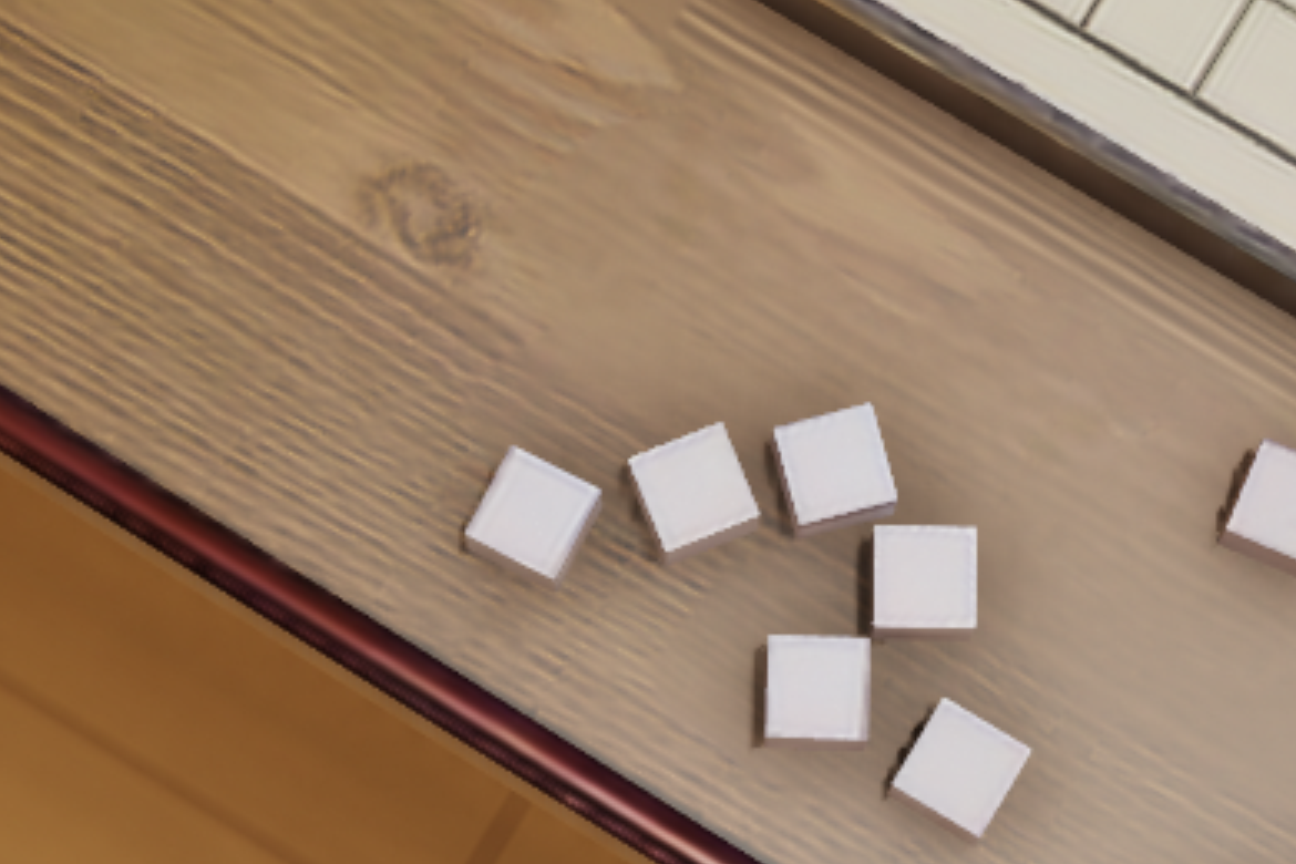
How wide does the hand have to open to take the white cube at x=536, y=506?
1.1 cm
